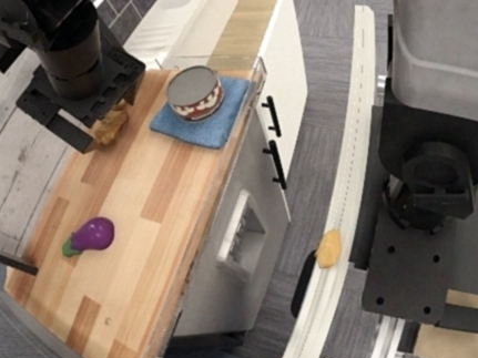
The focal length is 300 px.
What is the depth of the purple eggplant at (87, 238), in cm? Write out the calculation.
True size ≈ 3.3 cm
Endpoints: (84, 222), (90, 250)
Apparent size = √((90 − 84)² + (250 − 222)²) = 29 px
Distance = focal length × true size ÷ apparent size = 300 × 3.3 ÷ 29 = 34.1 cm
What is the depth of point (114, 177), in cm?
37.3
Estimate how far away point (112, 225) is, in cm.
33.7
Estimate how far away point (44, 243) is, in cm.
37.1
